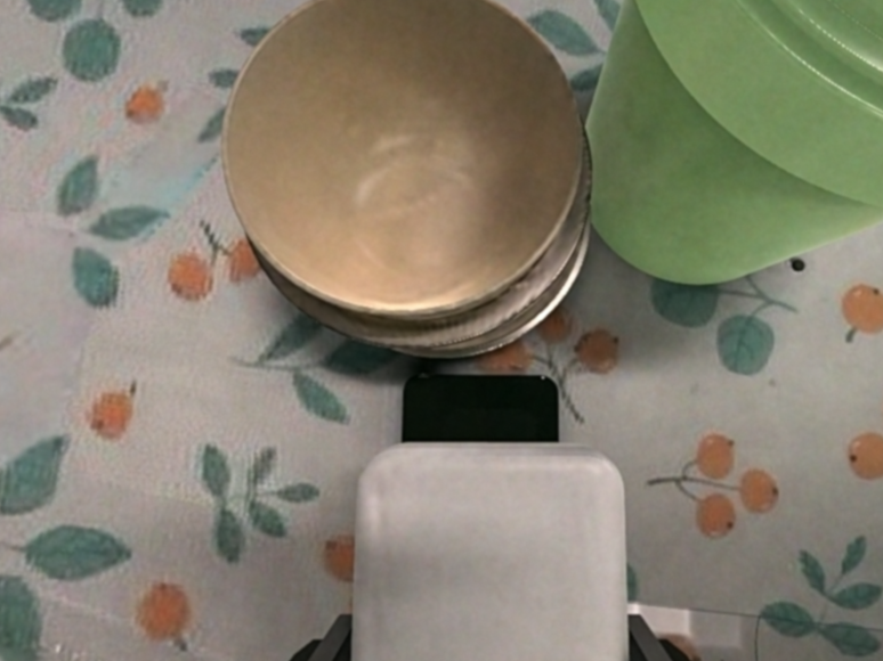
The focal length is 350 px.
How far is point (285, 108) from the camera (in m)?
0.129
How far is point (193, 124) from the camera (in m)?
0.181
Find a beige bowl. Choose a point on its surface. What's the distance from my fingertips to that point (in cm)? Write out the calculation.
Where the fingertips would meet: pixel (490, 653), depth ≈ 8.9 cm
Beige bowl: pixel (411, 143), depth ≈ 16.3 cm
Forward = object depth - fingertip depth = 16.3 - 8.9 = 7.4 cm
Right of the fingertips ≈ -3.7 cm
Down from the fingertips ≈ -17.8 cm
Total distance = sqrt(forward^2 + right^2 + down^2) = sqrt(7.4^2 + (-3.7)^2 + (-17.8)^2) = 19.6 cm
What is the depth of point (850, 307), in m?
0.173
